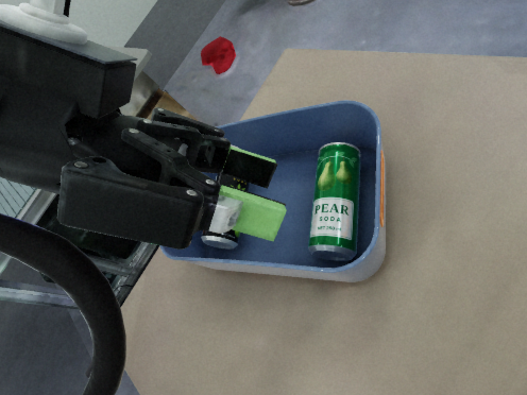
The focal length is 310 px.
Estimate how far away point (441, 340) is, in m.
0.282
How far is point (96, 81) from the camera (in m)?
0.153
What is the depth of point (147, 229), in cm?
13.8
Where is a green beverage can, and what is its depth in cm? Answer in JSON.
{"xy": [333, 236], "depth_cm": 31.9}
